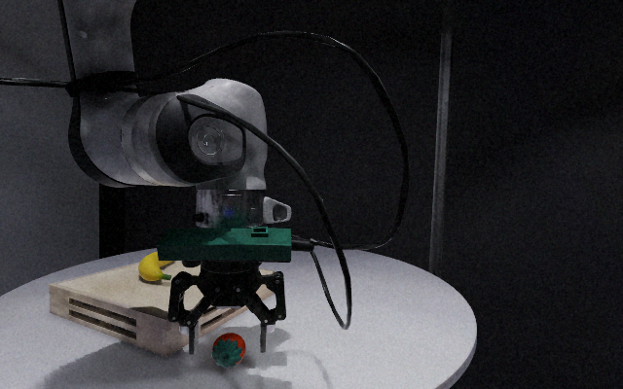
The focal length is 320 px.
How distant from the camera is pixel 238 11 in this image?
4.542 ft

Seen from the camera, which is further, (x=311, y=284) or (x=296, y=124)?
(x=296, y=124)

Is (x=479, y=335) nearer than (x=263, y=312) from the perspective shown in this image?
No

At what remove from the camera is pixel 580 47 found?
1.114 meters

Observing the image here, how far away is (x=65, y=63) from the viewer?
1.268m

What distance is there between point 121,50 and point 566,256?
56.60 inches

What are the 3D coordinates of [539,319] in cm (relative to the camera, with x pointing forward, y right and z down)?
(117.6, 84.5, 46.3)

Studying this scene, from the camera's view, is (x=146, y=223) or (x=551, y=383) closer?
(x=551, y=383)

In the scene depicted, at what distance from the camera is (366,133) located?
4.190ft

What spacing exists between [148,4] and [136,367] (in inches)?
64.36

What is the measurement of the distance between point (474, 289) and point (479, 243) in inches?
7.00

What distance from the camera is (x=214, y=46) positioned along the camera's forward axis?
141.7 cm

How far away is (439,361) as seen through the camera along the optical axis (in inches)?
17.96

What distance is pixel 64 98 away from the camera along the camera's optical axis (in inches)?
49.99

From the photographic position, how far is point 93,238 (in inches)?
56.15

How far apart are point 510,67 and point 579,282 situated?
32.19 inches

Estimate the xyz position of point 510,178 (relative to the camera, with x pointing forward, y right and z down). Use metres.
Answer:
(1.176, 0.737, -0.059)

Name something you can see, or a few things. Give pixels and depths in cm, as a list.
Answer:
- yellow banana (150, 272): 58.3 cm
